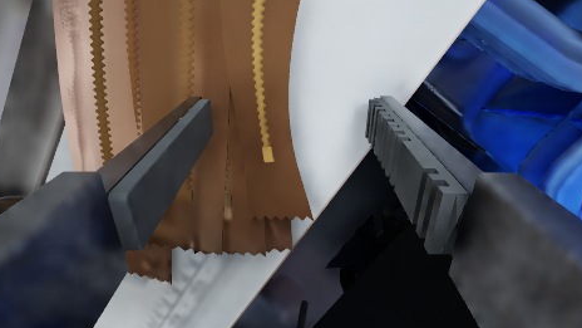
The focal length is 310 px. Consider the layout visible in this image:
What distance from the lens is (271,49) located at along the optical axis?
0.103 m

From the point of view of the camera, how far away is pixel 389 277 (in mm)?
617

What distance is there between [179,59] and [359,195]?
2.842 feet

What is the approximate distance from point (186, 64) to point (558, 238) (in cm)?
10.5

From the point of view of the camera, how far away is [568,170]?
0.540 feet

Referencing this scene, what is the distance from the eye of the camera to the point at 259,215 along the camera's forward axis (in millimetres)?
123

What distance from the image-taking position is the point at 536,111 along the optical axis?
258mm

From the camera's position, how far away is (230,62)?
0.105 meters

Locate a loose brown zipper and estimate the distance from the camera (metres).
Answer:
[237, 224], 0.127 metres

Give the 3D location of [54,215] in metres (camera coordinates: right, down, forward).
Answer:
(-0.028, 0.006, 0.037)

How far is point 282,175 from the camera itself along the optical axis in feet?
0.379

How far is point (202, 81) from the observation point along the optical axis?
0.354 ft

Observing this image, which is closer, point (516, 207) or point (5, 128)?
point (516, 207)

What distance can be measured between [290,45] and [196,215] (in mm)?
74

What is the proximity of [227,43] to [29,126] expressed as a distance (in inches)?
4.04

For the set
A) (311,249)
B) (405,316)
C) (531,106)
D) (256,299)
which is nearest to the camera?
(531,106)

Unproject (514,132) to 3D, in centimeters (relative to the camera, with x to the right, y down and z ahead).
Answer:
(18.5, -2.7, 26.5)
